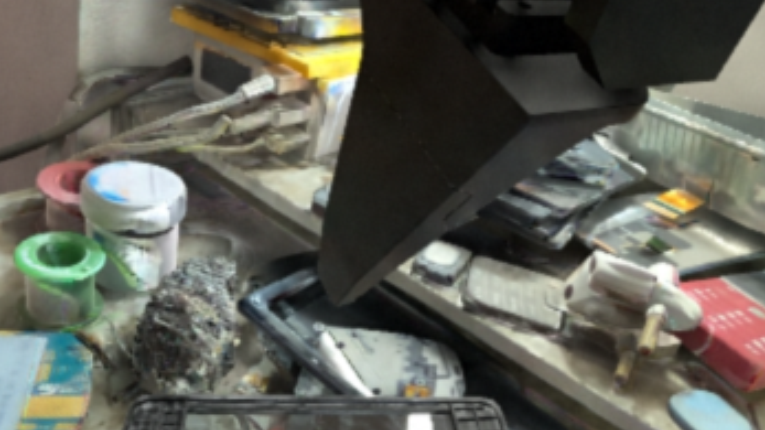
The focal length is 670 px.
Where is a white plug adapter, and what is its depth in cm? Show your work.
Location: (653, 305)
Edges: (588, 337), (677, 271)
Apparent size = sqrt((677 - 588)^2 + (337 - 271)^2) = 111 px
True size ≈ 4.1 cm
Distance = focal length * true size / apparent size = 670 * 4.1 / 111 = 24.7 cm
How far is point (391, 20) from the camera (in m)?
0.121
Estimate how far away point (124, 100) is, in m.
0.331
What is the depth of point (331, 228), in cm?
14.5
